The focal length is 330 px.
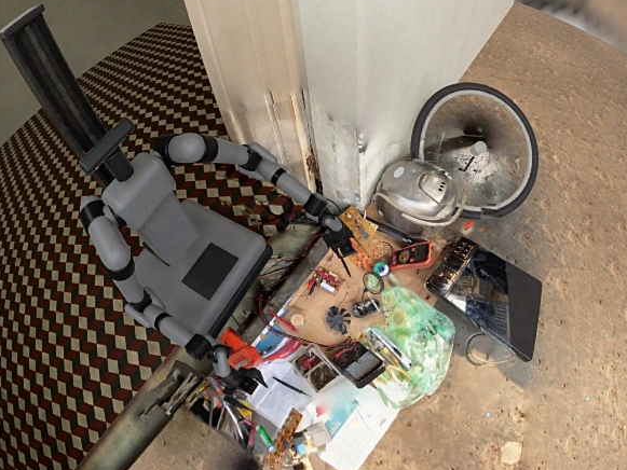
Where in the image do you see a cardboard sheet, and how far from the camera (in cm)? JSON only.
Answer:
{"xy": [313, 316], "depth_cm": 117.0}

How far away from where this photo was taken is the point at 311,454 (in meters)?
0.921

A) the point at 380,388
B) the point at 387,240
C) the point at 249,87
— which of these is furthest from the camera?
the point at 387,240

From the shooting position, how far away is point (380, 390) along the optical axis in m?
0.998

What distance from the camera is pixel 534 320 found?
1012 mm

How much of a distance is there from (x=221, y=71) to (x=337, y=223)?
765 mm

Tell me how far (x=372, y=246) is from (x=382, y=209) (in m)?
0.147

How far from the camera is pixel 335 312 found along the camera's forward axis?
3.805 ft

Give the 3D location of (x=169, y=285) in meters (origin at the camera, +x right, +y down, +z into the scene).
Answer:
(-0.561, 0.201, 1.212)

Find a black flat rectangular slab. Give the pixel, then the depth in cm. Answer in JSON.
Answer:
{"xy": [508, 306], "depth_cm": 105.2}

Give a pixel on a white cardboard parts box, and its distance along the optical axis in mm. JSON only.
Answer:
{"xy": [312, 373], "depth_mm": 970}

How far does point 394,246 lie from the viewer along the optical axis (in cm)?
128.5

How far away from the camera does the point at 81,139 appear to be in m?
0.703

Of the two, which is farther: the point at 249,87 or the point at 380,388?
the point at 249,87

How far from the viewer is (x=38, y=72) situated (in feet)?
1.670

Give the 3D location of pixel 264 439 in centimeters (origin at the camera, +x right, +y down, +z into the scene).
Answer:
(-16.5, 68.0, 95.6)

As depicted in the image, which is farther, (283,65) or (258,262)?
(258,262)

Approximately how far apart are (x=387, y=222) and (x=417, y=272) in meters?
0.231

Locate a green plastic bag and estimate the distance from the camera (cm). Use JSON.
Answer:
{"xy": [414, 319], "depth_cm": 109.8}

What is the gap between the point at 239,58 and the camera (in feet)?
3.447

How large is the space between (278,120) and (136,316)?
2.793 ft
